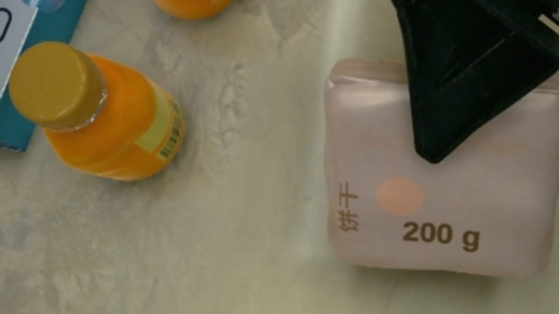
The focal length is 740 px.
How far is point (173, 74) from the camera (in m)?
0.465
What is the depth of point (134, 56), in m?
0.469
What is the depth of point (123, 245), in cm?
45.1
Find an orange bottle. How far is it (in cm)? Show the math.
Position in the image: (152, 118)
Edges: (90, 173), (143, 75)
Span in pixels = sqrt((143 - 90)^2 + (173 - 75)^2) = 111 px
True span ≈ 6.1 cm
Depth = focal length * true span / span in pixels = 740 * 6.1 / 111 = 40.7 cm
